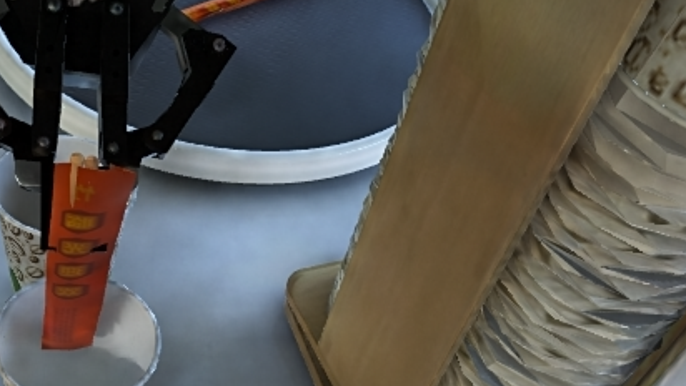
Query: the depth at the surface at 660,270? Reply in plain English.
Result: Along the camera's viewing axis, the surface at 660,270 is 40.7 cm out.
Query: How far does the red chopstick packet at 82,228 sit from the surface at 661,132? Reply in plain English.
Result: distance from the surface at 661,132 to the red chopstick packet at 82,228 is roughly 22.3 cm
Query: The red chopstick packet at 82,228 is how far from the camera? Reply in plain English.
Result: From the viewpoint of this photo, the red chopstick packet at 82,228 is 35.7 cm away.
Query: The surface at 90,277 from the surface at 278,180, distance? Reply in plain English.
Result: The distance from the surface at 90,277 to the surface at 278,180 is 35.1 cm.
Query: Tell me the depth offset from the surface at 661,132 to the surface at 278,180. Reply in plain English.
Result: Seen from the camera, the surface at 278,180 lies further off than the surface at 661,132 by about 37.9 cm.
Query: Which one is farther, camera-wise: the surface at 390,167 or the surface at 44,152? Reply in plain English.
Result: Checking the surface at 390,167 against the surface at 44,152, the farther from the camera turns out to be the surface at 390,167.
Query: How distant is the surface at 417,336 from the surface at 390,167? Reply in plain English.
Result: The 3D distance between the surface at 390,167 and the surface at 417,336 comes to 9.2 cm.
